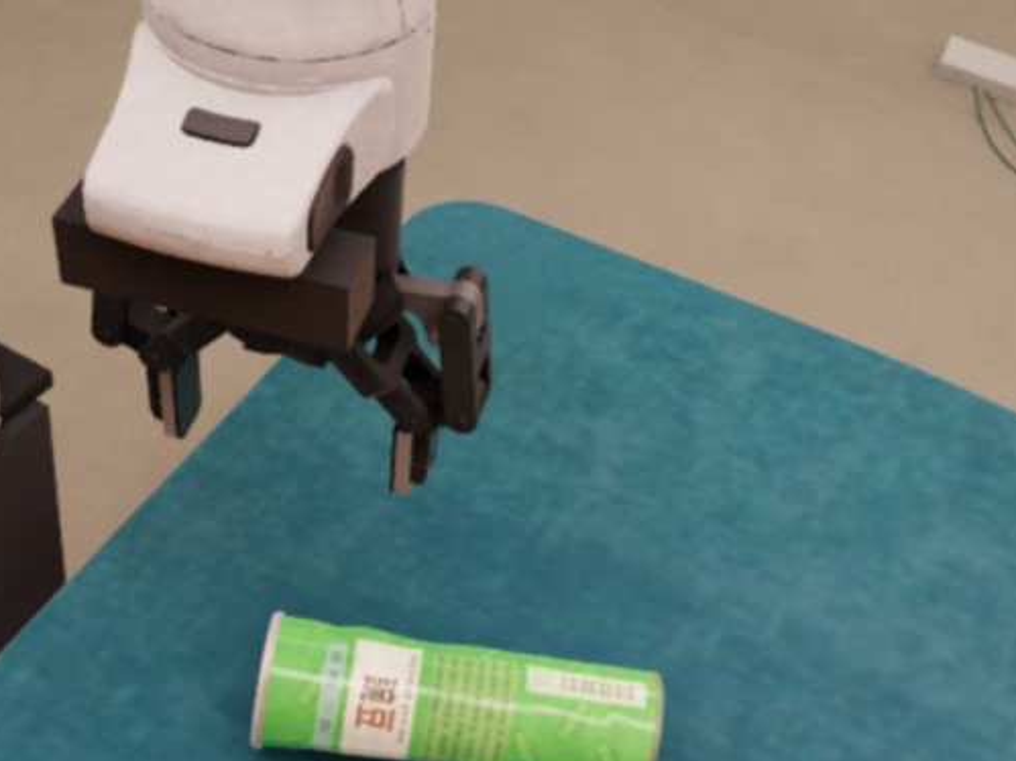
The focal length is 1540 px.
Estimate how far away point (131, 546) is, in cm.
88.9
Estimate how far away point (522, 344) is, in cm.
106.6
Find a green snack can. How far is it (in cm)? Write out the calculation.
Pixel: (422, 717)
Edges: (268, 679), (659, 735)
Apparent size = √((659 - 268)² + (735 - 679)²) = 395 px
True size ≈ 20.0 cm
Depth = focal length × true size / apparent size = 1540 × 20.0 / 395 = 78.0 cm
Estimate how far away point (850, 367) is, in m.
1.109
